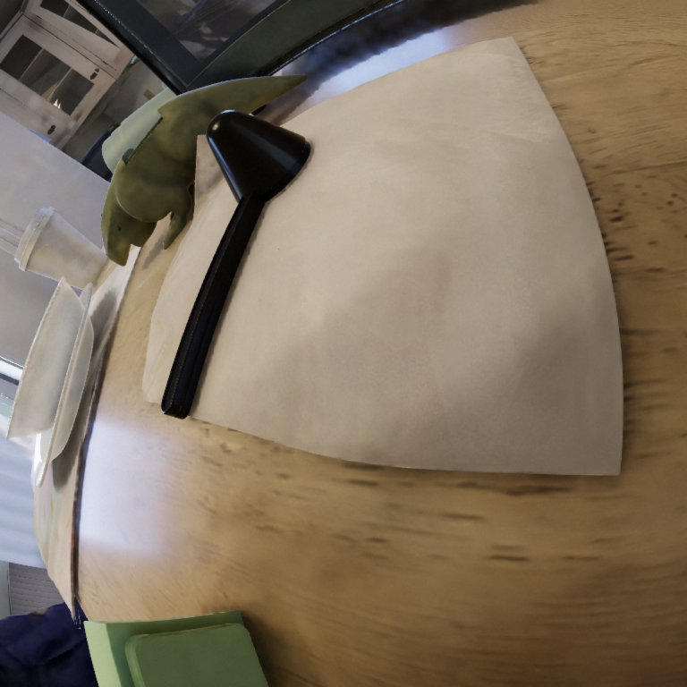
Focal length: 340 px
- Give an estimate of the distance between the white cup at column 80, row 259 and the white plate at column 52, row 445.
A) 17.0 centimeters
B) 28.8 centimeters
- B) 28.8 centimeters
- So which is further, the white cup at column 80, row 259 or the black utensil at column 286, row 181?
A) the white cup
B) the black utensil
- A) the white cup
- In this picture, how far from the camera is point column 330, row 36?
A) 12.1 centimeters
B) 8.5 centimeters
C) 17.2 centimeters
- A) 12.1 centimeters
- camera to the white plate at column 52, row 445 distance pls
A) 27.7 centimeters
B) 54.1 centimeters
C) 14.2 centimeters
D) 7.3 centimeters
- C) 14.2 centimeters
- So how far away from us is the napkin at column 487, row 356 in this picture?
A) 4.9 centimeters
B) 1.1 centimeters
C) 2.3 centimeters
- A) 4.9 centimeters
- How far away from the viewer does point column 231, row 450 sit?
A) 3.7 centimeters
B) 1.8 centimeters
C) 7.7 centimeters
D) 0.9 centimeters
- C) 7.7 centimeters
